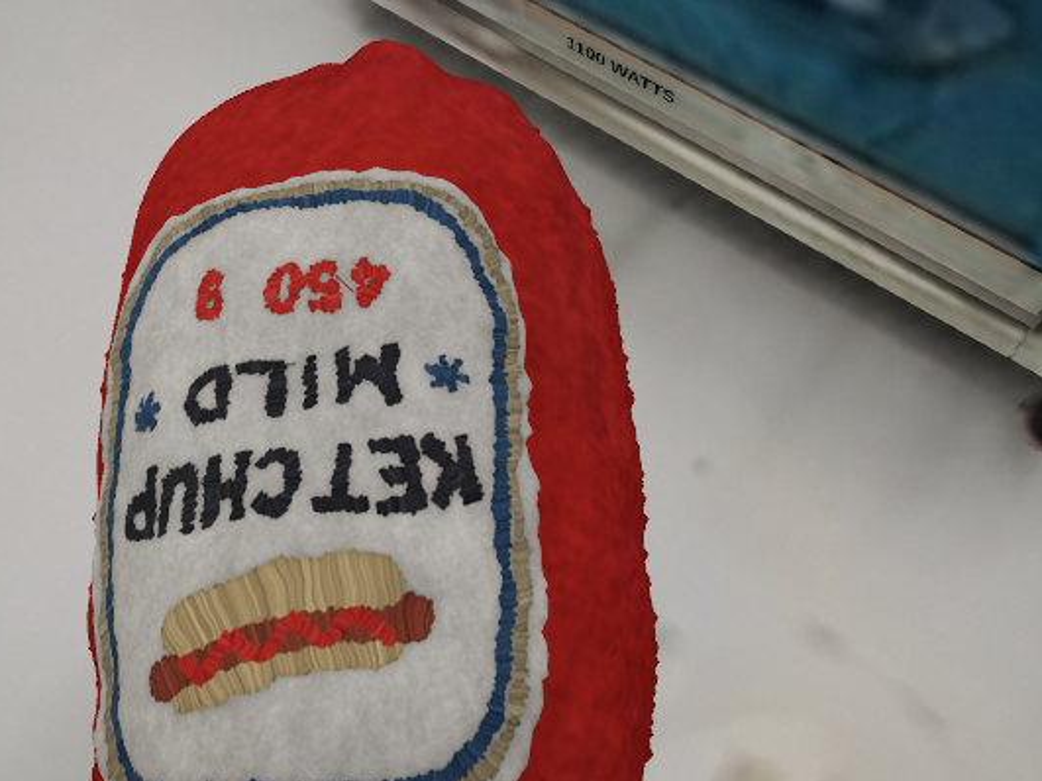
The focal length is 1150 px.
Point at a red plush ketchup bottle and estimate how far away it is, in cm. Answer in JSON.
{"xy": [354, 466], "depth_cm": 12.3}
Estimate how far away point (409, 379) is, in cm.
12.7
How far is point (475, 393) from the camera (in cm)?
12.8
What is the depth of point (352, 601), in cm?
11.8
